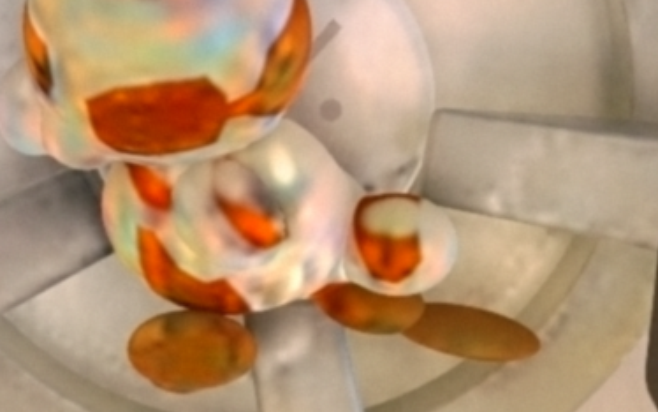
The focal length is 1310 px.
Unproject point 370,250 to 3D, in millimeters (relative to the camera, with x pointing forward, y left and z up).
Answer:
(163, -5, -6)

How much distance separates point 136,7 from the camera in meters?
0.140

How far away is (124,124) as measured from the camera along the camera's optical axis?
14.7 centimetres

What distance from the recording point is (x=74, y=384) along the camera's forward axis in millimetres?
197

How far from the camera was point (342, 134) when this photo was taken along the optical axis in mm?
178

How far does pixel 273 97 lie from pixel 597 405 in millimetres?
86

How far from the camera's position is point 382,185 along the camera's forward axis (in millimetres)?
184

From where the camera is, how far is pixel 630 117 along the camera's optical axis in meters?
0.184

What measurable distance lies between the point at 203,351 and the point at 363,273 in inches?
0.89

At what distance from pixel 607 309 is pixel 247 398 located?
0.056 m

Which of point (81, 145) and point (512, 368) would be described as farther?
point (512, 368)

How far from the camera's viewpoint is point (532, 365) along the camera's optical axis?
0.193m

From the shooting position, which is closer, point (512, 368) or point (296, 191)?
point (296, 191)

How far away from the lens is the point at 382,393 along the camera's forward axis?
203 millimetres

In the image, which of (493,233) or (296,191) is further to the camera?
(493,233)

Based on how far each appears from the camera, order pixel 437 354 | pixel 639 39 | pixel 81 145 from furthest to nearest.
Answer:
pixel 437 354
pixel 639 39
pixel 81 145

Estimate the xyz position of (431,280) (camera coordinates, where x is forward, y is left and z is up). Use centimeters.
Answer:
(16.6, -1.3, -0.9)

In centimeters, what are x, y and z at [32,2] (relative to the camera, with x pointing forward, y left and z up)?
(14.7, 3.3, 2.3)

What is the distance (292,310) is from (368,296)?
0.039 ft

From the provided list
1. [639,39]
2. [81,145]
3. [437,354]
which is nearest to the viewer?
[81,145]

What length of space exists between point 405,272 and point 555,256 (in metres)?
0.042

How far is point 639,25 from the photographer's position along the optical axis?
0.180 m
